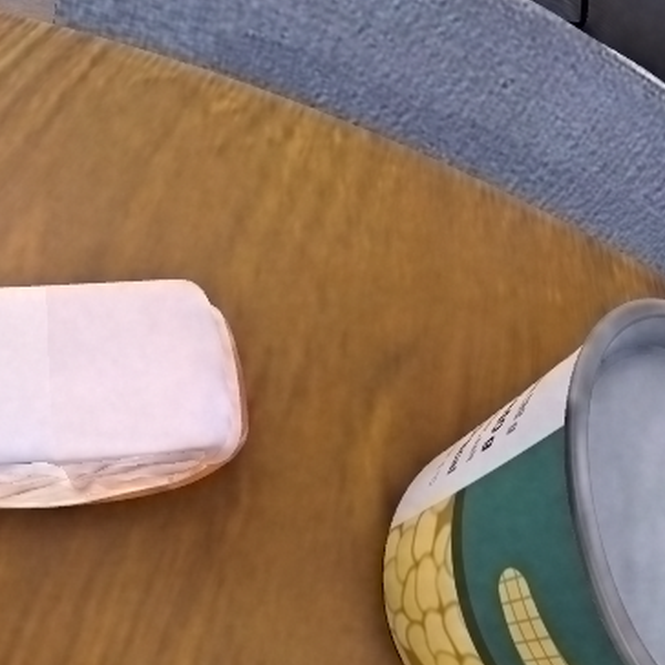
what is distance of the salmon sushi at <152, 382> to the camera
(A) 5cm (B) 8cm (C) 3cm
B

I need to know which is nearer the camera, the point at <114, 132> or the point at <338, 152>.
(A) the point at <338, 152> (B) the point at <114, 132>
B

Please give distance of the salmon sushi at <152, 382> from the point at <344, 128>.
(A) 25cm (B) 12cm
B

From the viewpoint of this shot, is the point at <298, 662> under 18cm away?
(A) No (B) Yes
B

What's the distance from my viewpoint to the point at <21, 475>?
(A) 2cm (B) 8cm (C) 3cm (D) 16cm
B

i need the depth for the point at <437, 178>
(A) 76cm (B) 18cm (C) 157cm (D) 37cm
B

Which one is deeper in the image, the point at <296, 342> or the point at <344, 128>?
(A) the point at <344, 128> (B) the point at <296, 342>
A

